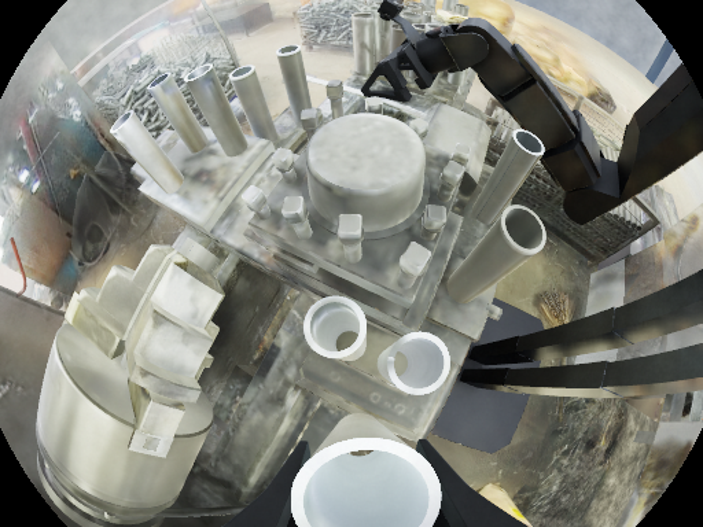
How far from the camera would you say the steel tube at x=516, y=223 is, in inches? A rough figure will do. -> It's about 8 in away.
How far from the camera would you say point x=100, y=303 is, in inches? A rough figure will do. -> It's about 7 in away.
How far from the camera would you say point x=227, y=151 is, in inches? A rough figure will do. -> It's about 16 in away.
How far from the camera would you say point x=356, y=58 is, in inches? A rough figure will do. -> It's about 21 in away.
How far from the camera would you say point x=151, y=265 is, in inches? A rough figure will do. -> It's about 8 in away.
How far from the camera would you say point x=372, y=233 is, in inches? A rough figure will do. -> It's about 8 in away.
